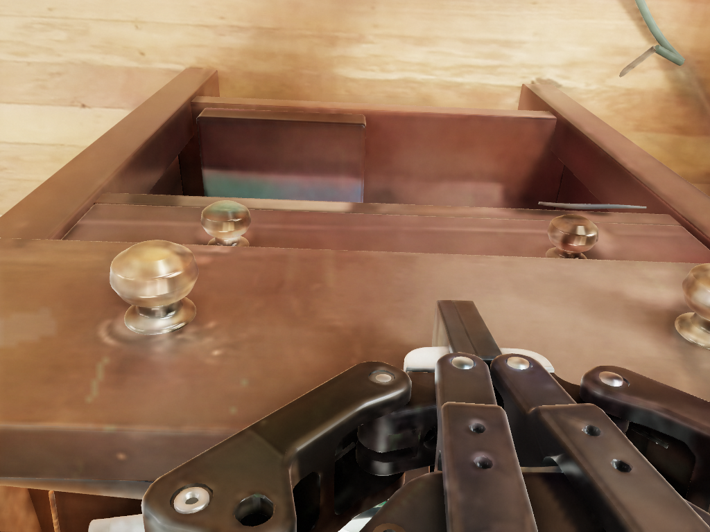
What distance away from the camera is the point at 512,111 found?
1.983 feet

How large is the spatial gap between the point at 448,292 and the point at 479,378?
9.4 cm

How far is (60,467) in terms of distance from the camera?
152mm

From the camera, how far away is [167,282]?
0.17m

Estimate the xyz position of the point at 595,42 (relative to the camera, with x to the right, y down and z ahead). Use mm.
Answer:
(292, -272, 693)

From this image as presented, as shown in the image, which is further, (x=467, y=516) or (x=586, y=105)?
(x=586, y=105)

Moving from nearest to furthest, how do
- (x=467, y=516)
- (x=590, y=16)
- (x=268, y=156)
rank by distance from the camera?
(x=467, y=516), (x=268, y=156), (x=590, y=16)

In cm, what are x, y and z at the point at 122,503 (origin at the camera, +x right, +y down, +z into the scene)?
(-11.0, 11.3, 27.0)

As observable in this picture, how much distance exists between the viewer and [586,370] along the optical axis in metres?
0.17

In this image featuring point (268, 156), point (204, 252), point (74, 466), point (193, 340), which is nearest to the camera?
point (74, 466)

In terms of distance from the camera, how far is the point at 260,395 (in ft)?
0.52

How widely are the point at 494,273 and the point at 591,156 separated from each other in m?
0.34

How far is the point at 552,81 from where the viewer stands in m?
0.71

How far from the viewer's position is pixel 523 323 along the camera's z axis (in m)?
0.20

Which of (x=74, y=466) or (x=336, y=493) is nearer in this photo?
(x=336, y=493)

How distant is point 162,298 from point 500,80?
0.64m

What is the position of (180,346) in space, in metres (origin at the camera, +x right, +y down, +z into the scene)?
(-0.054, 0.025, 0.176)

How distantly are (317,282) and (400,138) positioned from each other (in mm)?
416

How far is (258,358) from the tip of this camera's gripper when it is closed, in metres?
0.06

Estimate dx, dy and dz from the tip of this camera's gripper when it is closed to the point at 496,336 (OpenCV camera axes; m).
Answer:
(0.018, 0.004, 0.016)

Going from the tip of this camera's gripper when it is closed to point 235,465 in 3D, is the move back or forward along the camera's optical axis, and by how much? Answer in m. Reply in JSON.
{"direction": "back", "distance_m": 0.080}

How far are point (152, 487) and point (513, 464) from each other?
0.181 ft

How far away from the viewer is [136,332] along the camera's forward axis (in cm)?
17.9

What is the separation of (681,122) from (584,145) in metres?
0.32

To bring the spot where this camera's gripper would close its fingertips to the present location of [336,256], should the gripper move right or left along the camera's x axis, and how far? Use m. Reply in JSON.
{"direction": "left", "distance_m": 0.036}

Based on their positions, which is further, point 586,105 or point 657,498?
point 586,105

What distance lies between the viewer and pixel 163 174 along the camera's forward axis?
56.3cm
